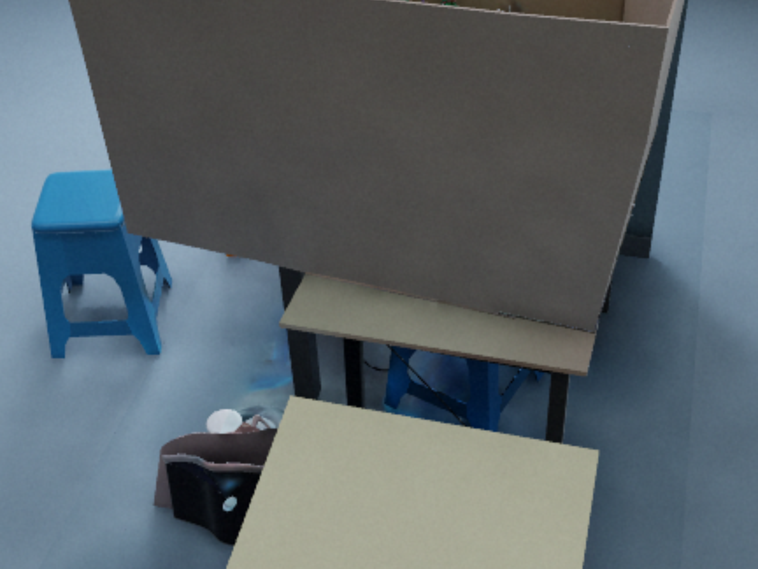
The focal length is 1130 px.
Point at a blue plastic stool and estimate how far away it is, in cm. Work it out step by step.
Pixel: (62, 218)
Edge pixels: (88, 170), (113, 335)
Size in pixels = sqrt((113 - 88)^2 + (335 - 170)^2) = 167 px
Real size ≈ 46.5 cm
Depth = focal length * real size / size in pixels = 1130 * 46.5 / 167 = 314.6 cm
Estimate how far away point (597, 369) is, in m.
3.055
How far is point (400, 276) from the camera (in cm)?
226.1
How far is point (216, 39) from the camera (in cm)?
204.6
